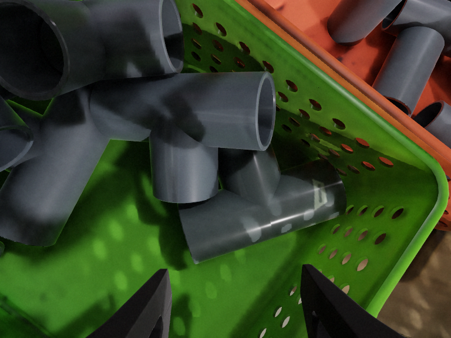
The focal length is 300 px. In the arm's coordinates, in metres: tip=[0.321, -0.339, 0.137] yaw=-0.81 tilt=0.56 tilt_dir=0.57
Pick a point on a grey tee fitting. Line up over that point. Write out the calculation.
Grey tee fitting: at (225, 107)
Where the gripper would land: (221, 251)
Gap right in the picture ≈ 0.001 m
Gap up in the picture ≈ 0.069 m
Picture right, in the arm's axes = (cos(yaw), sin(yaw)) = (cos(-0.81), sin(-0.81)) = (0.689, -0.724)
Picture up, in the arm's axes = (-sin(yaw), cos(yaw)) = (0.724, 0.689)
Move = gap right * picture right + gap up * picture up = 0.001 * (0.689, -0.724) + 0.069 * (0.724, 0.689) = (0.051, 0.047) m
Target = tip + move = (0.321, -0.339) + (0.051, 0.047) = (0.372, -0.292) m
Distance to move = sqrt(0.051^2 + 0.047^2) = 0.069 m
Lined up to begin with (within 0.02 m)? 0.069 >= 0.02, so no
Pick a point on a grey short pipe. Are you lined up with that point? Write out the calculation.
Grey short pipe: at (406, 80)
Where the gripper would land: (221, 251)
Gap right in the picture ≈ 0.123 m
Gap up in the picture ≈ 0.100 m
Picture right, in the arm's axes = (cos(yaw), sin(yaw)) = (cos(-0.81), sin(-0.81)) = (0.689, -0.724)
Picture up, in the arm's axes = (-sin(yaw), cos(yaw)) = (0.724, 0.689)
Move = gap right * picture right + gap up * picture up = 0.123 * (0.689, -0.724) + 0.100 * (0.724, 0.689) = (0.157, -0.020) m
Target = tip + move = (0.321, -0.339) + (0.157, -0.020) = (0.478, -0.359) m
Distance to move = sqrt(0.157^2 + (-0.020)^2) = 0.158 m
Lined up (within 0.02 m)? 0.158 >= 0.02, so no
